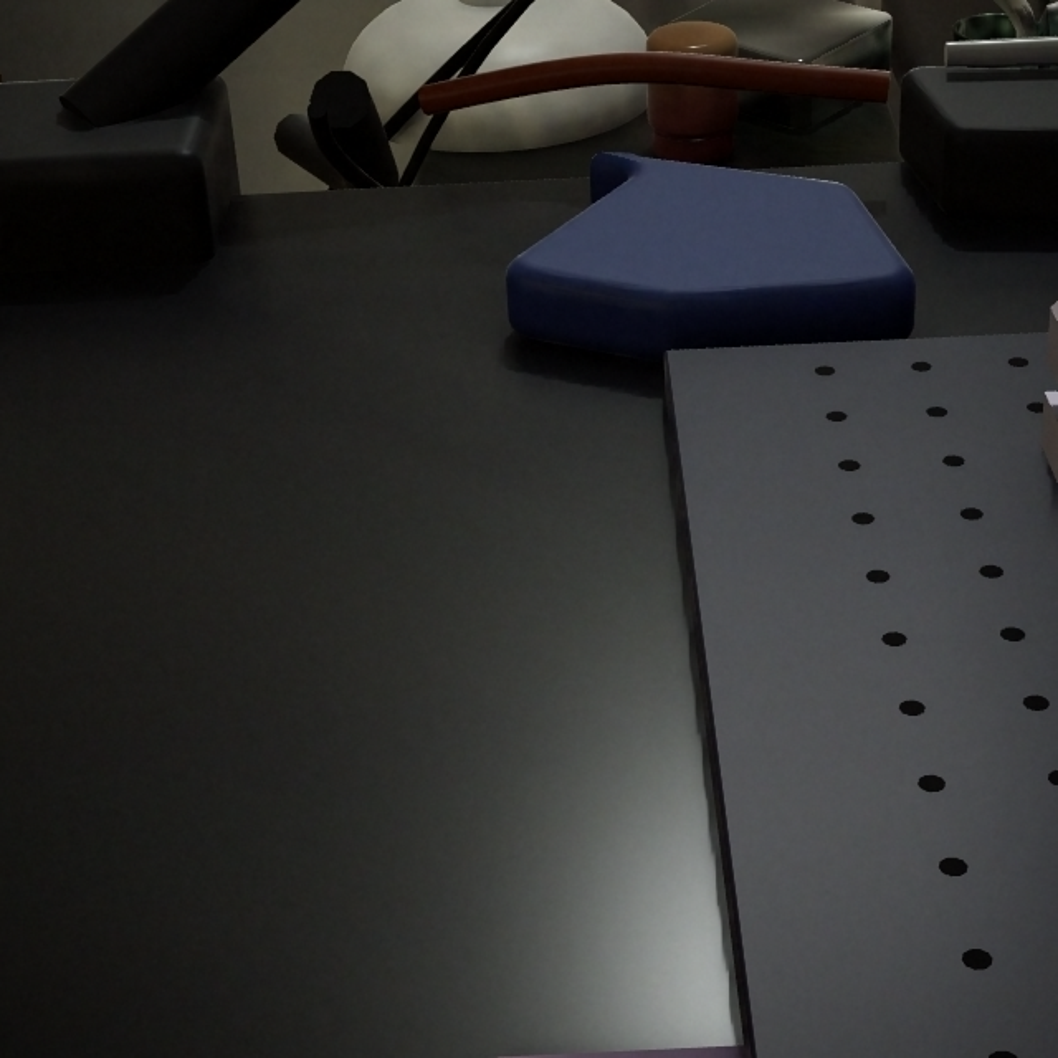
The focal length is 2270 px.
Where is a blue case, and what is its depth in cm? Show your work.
Position in the image: (683, 240)
Opposite edges: (535, 243), (915, 295)
Apparent size = √((915 - 535)² + (295 - 243)²) = 384 px
Real size ≈ 10.8 cm
Distance = focal length · real size / apparent size = 2270 · 10.8 / 384 = 63.8 cm
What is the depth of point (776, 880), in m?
0.414
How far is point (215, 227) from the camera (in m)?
0.707
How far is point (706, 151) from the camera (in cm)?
149.1
